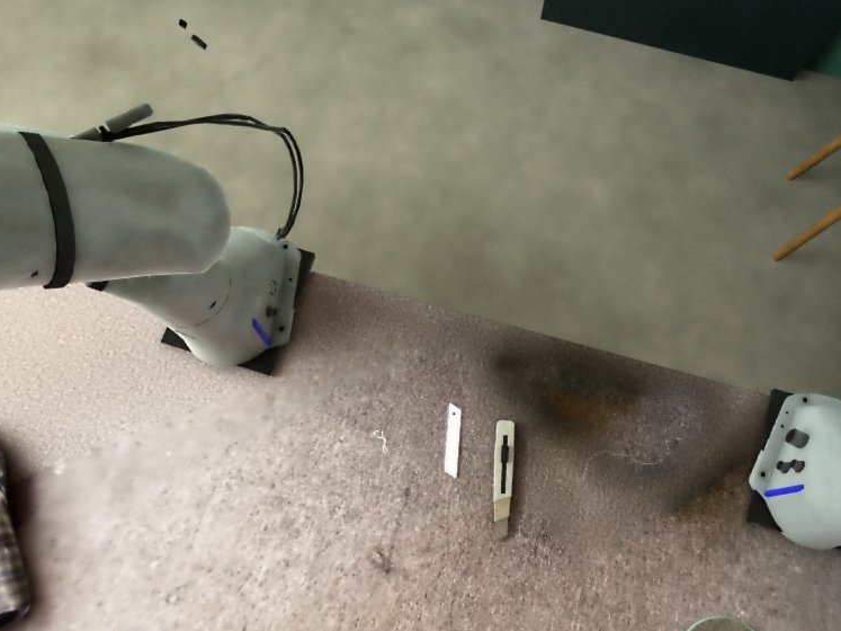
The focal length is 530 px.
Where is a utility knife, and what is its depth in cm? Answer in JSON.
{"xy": [502, 506], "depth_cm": 75.4}
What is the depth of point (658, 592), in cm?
74.3
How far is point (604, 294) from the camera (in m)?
1.67
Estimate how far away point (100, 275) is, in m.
0.43
